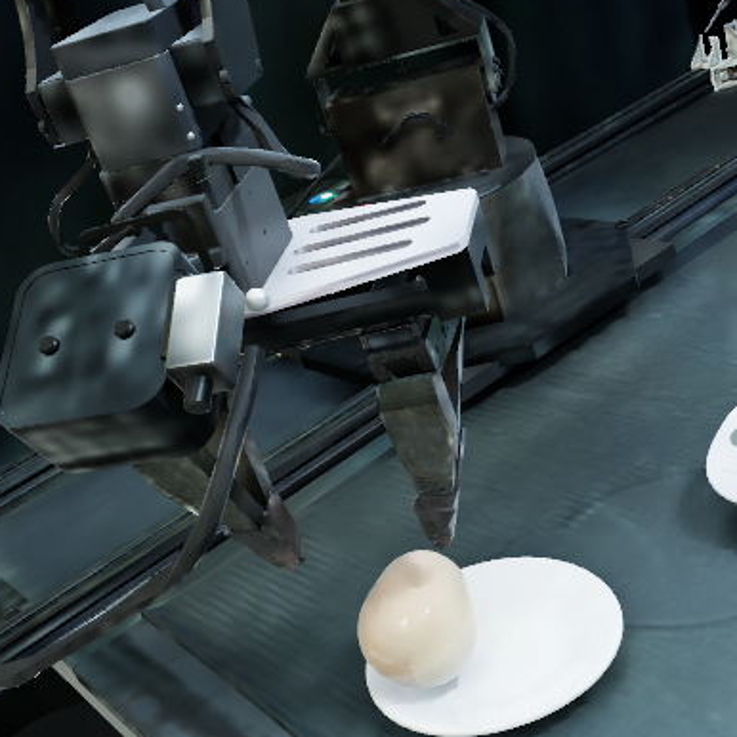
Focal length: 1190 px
Question: Estimate, in the real 3D scene, the distance from the surface at x=31, y=243 to the brown egg located at x=407, y=600.
Answer: 393 millimetres

Question: Is the surface at x=592, y=472 nearer to the camera than the surface at x=189, y=503, or the other way round?
Answer: the surface at x=189, y=503

Question: Give me the range from the camera to the brown egg located at x=407, y=600.
Answer: 424 millimetres

Question: please estimate depth for the surface at x=189, y=556
Answer: 263 millimetres

Question: How far is the surface at x=514, y=556 from me, looking through this camera?
Answer: 507 millimetres

